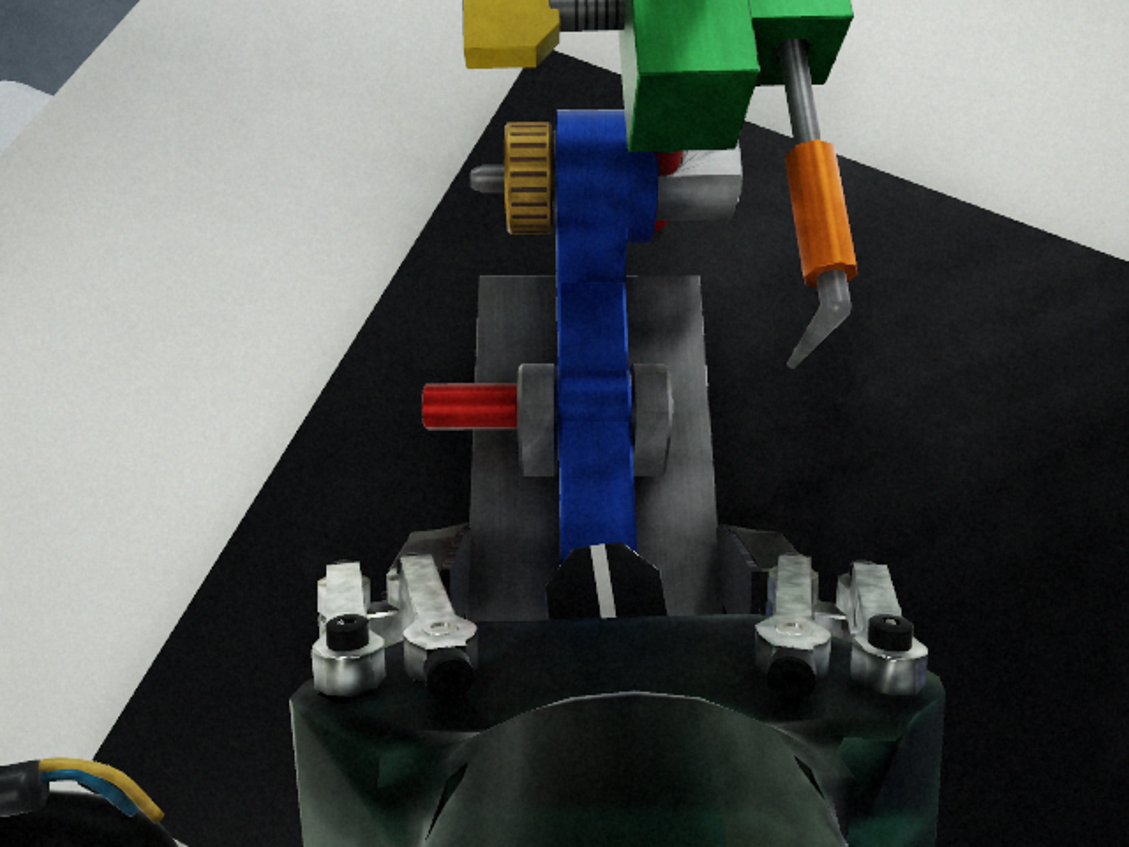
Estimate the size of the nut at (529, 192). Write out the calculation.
Real size ≈ 2.8 cm
Edge pixels: (529, 122), (529, 234)
Size in the image = 234 - 122 = 112 px
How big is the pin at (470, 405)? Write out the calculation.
Real size ≈ 2.4 cm
Edge pixels: (422, 405), (516, 405)
Size in the image = 516 - 422 = 94 px
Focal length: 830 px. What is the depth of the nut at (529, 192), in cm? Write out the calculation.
Distance from the camera = focal length * real size / size in the image = 830 * 2.8 / 112 = 20.8 cm
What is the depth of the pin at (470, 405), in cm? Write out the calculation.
Distance from the camera = focal length * real size / size in the image = 830 * 2.4 / 94 = 21.2 cm
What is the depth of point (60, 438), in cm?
27.6
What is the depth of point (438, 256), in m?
0.276
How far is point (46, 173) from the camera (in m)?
0.314
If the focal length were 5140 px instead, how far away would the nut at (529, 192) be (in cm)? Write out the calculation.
Distance from the camera = focal length * real size / size in the image = 5140 * 2.8 / 112 = 128.5 cm
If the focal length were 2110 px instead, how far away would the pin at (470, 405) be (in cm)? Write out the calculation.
Distance from the camera = focal length * real size / size in the image = 2110 * 2.4 / 94 = 53.9 cm
